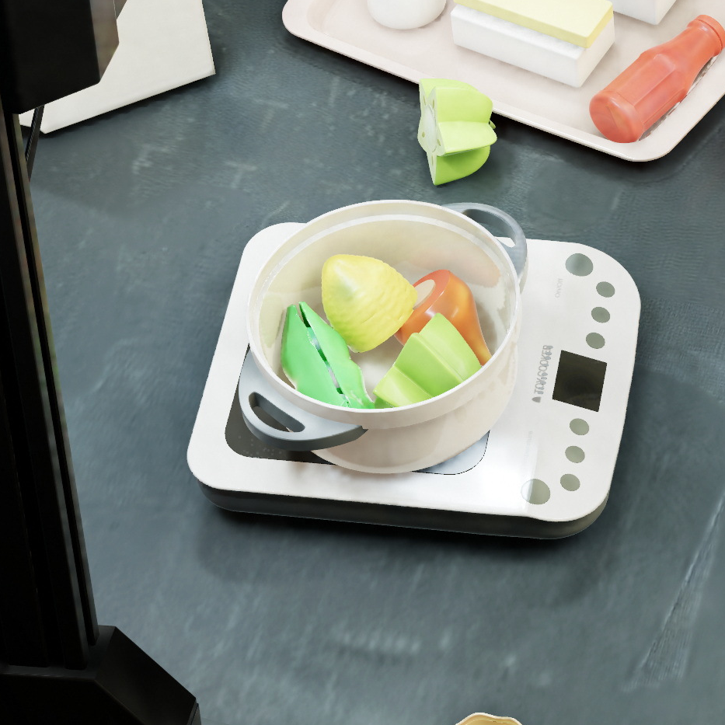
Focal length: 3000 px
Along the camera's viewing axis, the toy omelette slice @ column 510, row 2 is 143 cm out.
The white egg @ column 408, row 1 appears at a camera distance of 147 cm.
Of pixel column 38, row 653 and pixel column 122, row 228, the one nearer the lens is pixel column 38, row 653.
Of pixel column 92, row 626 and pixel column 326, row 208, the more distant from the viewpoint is pixel column 326, row 208.
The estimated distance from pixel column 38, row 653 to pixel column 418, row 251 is 36 cm.
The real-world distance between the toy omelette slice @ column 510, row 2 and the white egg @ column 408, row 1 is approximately 6 cm.
